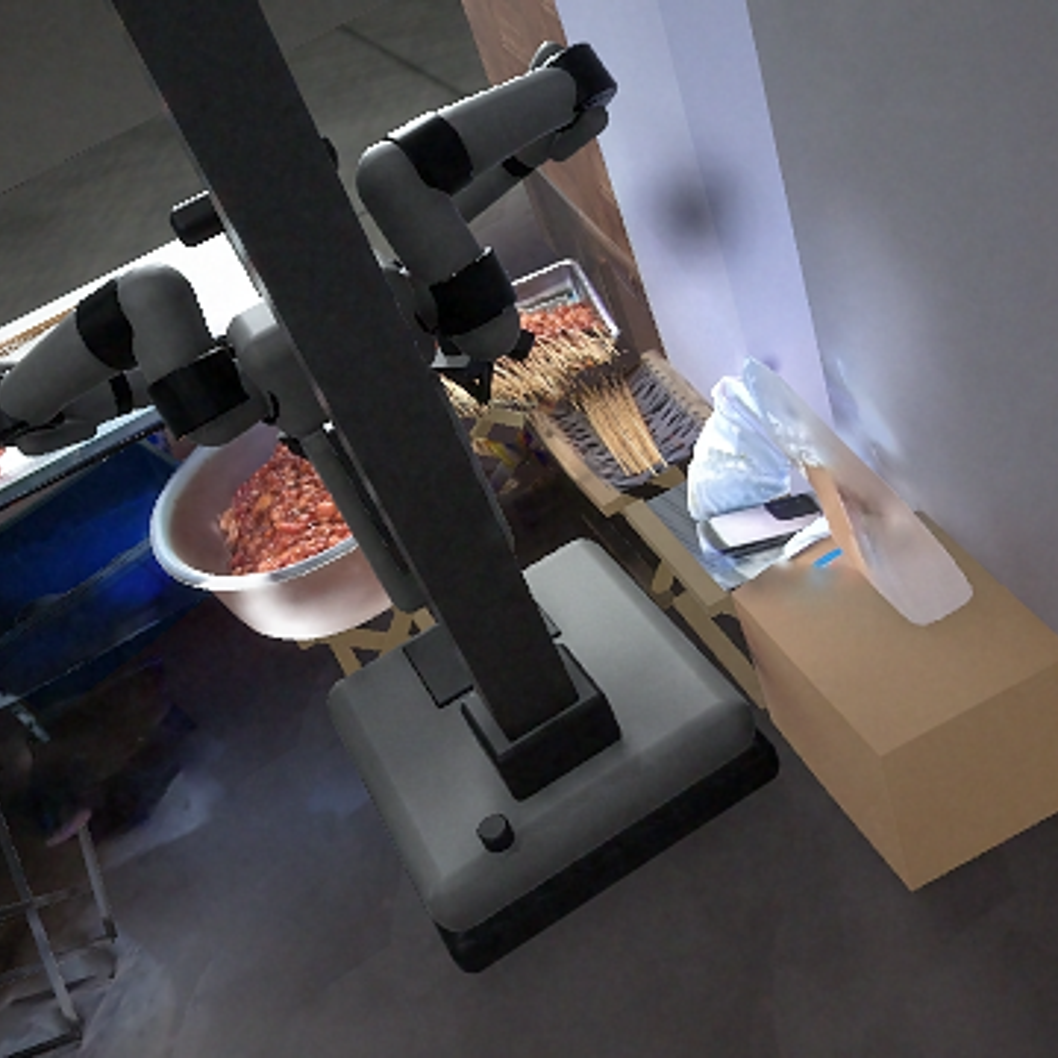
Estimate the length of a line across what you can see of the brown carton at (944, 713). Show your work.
Actual size ≈ 43.3 cm
Edge pixels: (810, 540), (1031, 825)
Size in the image = √((1031 - 810)² + (825 - 540)²) = 361 px
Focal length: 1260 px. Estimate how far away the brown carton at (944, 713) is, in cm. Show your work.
Distance = focal length · actual size / size in the image = 1260 · 43.3 / 361 = 151.1 cm
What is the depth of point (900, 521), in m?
1.488
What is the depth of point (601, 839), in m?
1.547
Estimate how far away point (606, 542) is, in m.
2.138
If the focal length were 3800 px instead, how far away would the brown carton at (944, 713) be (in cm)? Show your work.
Distance = focal length · actual size / size in the image = 3800 · 43.3 / 361 = 455.8 cm
